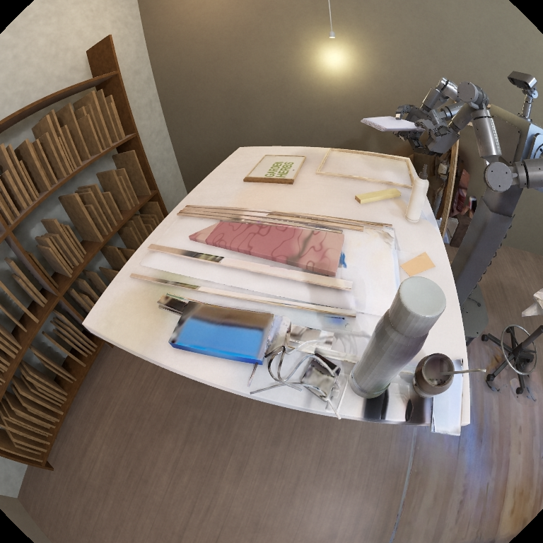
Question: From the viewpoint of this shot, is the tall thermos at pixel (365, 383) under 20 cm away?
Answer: No.

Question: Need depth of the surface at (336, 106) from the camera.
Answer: About 169.2 cm.

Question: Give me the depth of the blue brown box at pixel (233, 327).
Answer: About 60.7 cm.

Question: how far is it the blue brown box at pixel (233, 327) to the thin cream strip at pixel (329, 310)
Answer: About 25.3 cm.

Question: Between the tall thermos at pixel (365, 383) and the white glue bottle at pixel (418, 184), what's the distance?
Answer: About 71.8 cm.

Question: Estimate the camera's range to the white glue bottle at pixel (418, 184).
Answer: About 75.5 cm.

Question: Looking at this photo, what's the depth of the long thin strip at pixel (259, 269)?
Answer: About 73.8 cm.

